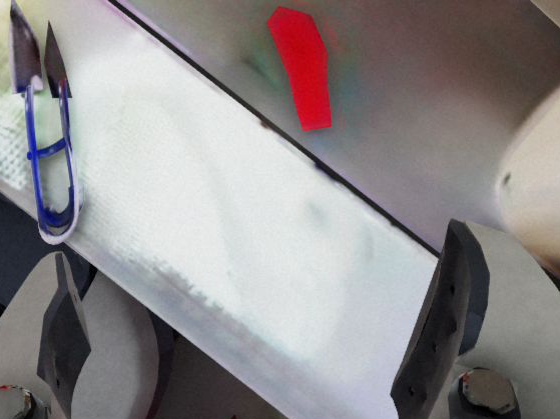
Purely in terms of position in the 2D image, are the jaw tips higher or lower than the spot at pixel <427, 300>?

In the 2D image, the jaw tips appear higher than the spot at pixel <427, 300>.

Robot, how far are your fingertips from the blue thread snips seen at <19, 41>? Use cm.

That's about 21.6 cm.

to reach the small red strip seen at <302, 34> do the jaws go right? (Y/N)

Y

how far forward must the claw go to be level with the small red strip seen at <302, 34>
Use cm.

About 17.9 cm, forward only.

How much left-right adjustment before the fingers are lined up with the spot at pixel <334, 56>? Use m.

About 0.040 m to the right.

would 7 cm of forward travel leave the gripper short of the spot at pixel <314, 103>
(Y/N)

Y

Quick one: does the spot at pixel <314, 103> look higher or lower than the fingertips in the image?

The spot at pixel <314, 103> is higher in the image.

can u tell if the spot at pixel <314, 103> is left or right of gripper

Right for the spot at pixel <314, 103>.

